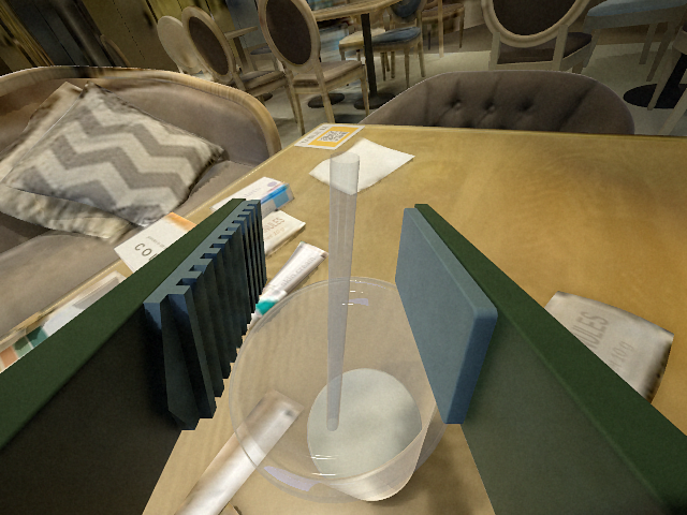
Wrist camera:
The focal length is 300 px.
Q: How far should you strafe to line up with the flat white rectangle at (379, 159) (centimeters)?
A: Roughly 6.9 cm to the right.
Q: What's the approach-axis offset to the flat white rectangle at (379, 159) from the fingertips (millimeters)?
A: It's 413 mm.
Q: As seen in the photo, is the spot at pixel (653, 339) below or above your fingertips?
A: In the photo, the spot at pixel (653, 339) is below the fingertips.
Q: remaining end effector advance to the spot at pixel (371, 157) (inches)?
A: 16.7 in more.
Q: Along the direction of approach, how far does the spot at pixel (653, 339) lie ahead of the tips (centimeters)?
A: Around 7.6 cm to go.
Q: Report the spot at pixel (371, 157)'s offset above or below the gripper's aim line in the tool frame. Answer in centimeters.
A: Move 3.7 cm down.
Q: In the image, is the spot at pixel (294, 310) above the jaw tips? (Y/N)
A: N.
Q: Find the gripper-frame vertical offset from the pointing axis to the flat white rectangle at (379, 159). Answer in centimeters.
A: It's 3.9 cm down in the gripper's frame.
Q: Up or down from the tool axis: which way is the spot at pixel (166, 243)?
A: Move the gripper down.
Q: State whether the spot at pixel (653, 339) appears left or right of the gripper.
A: Right, as far as I can tell.
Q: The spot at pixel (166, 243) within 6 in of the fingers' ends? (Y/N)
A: N.
